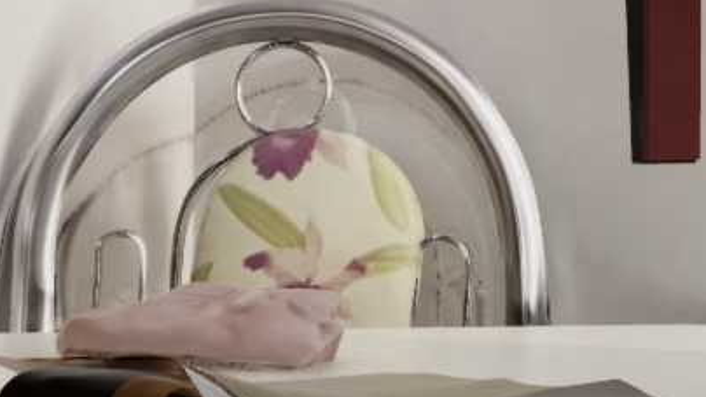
Of pixel 210,310 and the chair at 303,201, the more distant from the viewpoint is the chair at 303,201.
For the folded pink cloth at 210,331 versus pixel 640,58, the deeper object is the folded pink cloth at 210,331.
The z-distance from the camera to pixel 233,198 is 2.6 meters.
The z-distance from the camera to pixel 395,308 is 2.6 meters.
